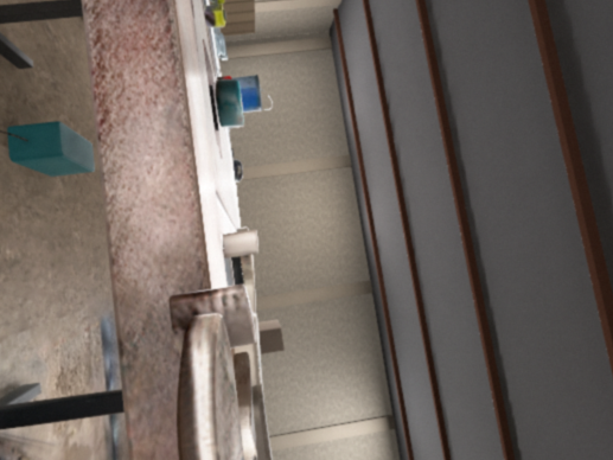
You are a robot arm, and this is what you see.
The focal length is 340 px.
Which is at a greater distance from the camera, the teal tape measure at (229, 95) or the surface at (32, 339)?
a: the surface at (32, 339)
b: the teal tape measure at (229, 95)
a
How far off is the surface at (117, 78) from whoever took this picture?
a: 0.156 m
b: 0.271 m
a
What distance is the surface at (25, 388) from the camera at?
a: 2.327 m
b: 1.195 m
b
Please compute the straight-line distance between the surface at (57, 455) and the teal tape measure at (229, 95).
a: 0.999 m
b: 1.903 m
b
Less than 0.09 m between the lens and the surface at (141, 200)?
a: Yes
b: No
b
